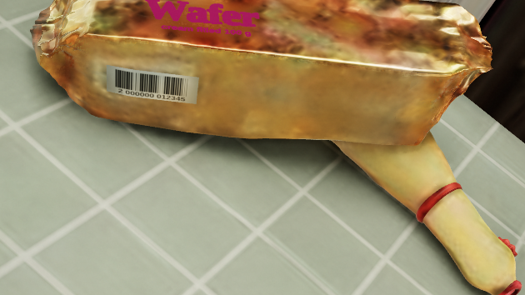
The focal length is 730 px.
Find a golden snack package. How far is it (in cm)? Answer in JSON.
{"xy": [148, 27], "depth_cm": 27.6}
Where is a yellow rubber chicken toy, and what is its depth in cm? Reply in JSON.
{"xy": [462, 235], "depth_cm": 32.2}
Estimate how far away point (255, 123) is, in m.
0.304
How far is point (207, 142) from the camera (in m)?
0.318
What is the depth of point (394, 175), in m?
0.332
